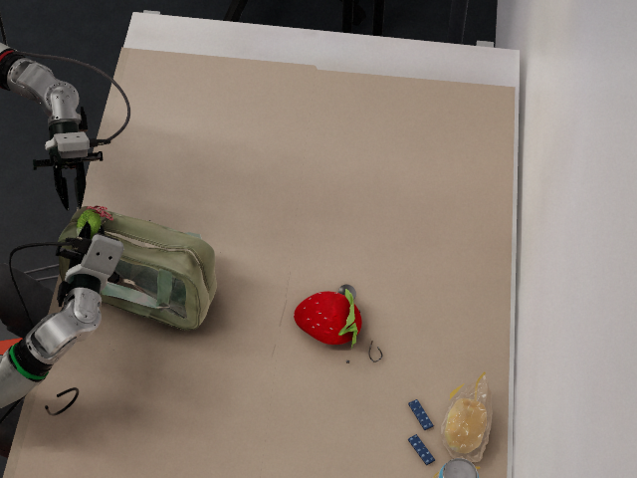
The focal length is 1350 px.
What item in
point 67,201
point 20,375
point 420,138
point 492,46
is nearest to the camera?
point 20,375

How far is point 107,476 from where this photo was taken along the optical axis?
6.969 ft

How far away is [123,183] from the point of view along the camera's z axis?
2.46 metres

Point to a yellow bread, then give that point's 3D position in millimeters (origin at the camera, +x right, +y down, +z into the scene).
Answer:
(474, 402), at (247, 259, 2144)

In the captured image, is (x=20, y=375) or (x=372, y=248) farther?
(x=372, y=248)

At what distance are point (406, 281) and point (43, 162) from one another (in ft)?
2.12

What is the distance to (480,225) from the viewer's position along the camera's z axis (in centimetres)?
241.3

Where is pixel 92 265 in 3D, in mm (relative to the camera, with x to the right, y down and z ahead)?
(-341, 40, 2036)

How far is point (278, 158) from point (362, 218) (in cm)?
20.4

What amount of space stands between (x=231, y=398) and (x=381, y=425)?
24.8 centimetres

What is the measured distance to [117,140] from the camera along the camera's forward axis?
251.4 cm

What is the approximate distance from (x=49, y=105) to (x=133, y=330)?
1.315ft

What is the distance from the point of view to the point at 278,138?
2521 millimetres

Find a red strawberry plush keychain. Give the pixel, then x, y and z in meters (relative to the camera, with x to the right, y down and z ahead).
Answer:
(329, 308), at (0.019, 0.115, 2.246)

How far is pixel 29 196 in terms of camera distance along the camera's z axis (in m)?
3.40

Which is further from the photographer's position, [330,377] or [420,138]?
[420,138]

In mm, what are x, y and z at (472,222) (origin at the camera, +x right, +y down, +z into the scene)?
(274, -29, 2416)

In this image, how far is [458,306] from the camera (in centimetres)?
231.4

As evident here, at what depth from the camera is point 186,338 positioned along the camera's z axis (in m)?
2.27
